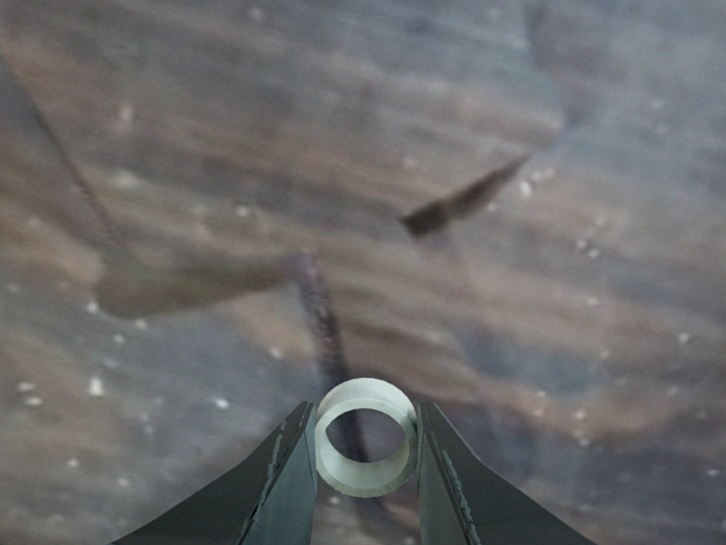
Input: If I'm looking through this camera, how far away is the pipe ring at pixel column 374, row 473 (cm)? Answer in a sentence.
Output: The distance from the camera to the pipe ring at pixel column 374, row 473 is 14.8 centimeters.
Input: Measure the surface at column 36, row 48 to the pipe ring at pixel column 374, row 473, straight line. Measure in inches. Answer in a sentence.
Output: The real-world distance between the surface at column 36, row 48 and the pipe ring at pixel column 374, row 473 is approximately 4.5 inches.
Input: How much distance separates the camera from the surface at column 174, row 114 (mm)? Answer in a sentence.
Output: The distance from the camera to the surface at column 174, row 114 is 160 millimeters.
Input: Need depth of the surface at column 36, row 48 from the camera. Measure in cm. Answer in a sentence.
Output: The distance between the lens and the surface at column 36, row 48 is 15.7 centimeters.
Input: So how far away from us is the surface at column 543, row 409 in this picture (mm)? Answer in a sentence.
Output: The distance from the camera to the surface at column 543, row 409 is 177 millimeters.
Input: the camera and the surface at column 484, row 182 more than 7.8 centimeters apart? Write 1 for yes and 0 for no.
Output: 1
